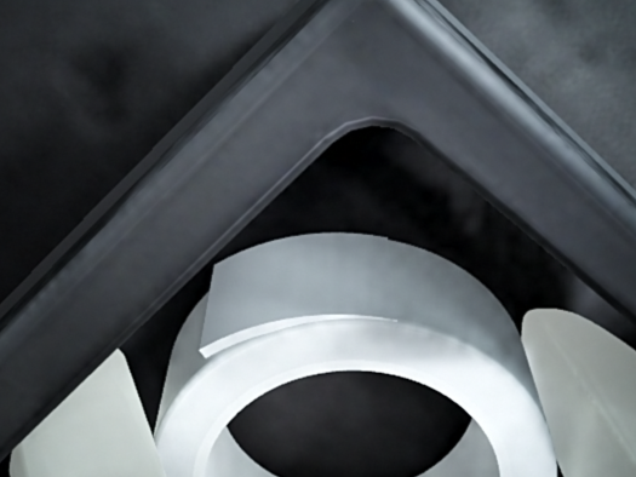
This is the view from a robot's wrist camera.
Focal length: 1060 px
The z-distance from the camera to pixel (429, 202) is 129 mm.
Going straight from pixel (429, 202) to pixel (631, 23) covers 31 mm.
Pixel (199, 457) sits 120 mm from the camera.
The camera sees pixel (244, 220) at a depth of 81 mm.
Pixel (377, 288) and pixel (244, 220) sit about 39 mm from each other.
From where the picture was taken, pixel (296, 61) is about 75 mm away.
